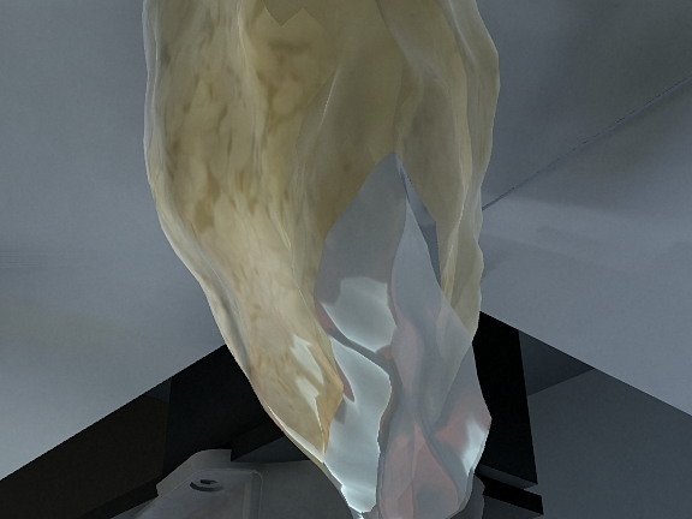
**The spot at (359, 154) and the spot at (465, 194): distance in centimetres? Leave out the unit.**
4.7

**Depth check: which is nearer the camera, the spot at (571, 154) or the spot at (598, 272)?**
spot at (571, 154)

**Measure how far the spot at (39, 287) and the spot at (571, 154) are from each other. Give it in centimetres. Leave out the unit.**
18.2

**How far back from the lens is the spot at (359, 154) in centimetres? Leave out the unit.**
8.9

